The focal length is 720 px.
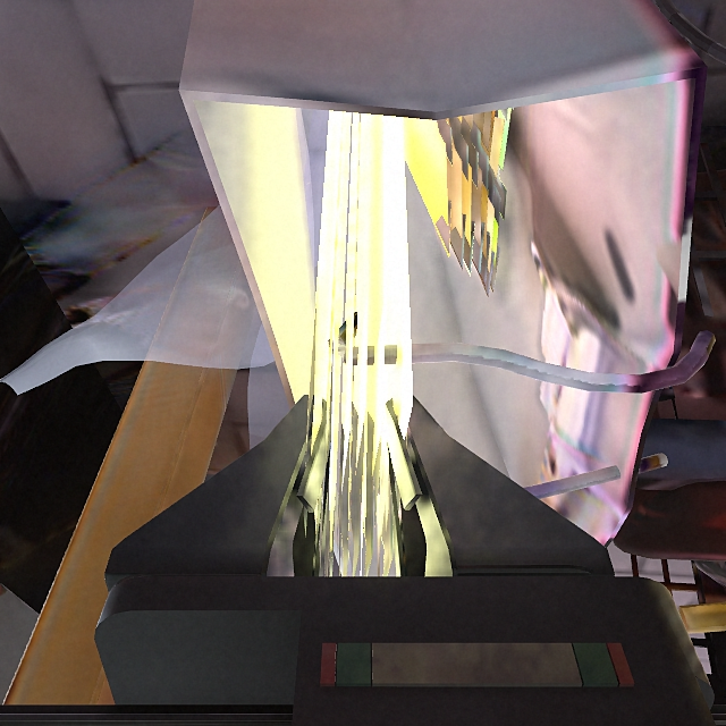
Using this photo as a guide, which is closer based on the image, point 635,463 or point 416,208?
point 635,463

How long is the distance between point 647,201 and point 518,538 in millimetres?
90

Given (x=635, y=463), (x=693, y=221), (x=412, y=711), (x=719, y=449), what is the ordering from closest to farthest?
(x=412, y=711), (x=635, y=463), (x=719, y=449), (x=693, y=221)

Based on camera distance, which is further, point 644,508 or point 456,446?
point 644,508

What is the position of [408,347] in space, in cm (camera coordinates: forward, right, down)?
(13.4, 0.9, -0.3)

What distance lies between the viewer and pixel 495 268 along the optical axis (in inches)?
11.79

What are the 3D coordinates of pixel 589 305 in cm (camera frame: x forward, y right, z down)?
(20.5, 6.4, -1.6)

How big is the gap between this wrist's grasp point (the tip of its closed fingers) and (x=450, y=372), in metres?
0.217

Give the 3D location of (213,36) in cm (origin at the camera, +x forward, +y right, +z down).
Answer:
(12.4, -2.5, -5.6)

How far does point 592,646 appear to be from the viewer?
0.262 feet

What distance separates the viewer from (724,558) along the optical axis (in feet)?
1.099

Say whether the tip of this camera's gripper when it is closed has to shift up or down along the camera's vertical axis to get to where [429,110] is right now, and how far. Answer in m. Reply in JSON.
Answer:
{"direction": "up", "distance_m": 0.055}

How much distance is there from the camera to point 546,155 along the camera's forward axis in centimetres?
21.6

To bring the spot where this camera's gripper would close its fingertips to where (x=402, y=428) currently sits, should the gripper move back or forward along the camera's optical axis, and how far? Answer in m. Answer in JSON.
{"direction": "back", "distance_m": 0.032}

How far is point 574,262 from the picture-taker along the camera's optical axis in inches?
8.26

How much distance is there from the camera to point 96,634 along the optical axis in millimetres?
87

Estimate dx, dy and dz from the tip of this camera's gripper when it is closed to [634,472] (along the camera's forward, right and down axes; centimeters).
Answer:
(3.5, 7.7, 1.7)

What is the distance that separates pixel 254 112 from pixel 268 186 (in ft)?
0.059

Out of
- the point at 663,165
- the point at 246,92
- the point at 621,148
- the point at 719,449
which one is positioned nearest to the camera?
the point at 246,92

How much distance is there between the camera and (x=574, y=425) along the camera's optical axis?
24.7 cm

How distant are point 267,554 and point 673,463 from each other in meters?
0.262

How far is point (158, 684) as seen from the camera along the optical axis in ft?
0.303

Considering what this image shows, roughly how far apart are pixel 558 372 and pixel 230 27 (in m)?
0.096

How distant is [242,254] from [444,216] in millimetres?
150

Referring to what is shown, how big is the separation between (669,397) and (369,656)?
307 millimetres

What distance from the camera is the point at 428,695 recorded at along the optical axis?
0.075 meters

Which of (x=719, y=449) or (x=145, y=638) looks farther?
(x=719, y=449)
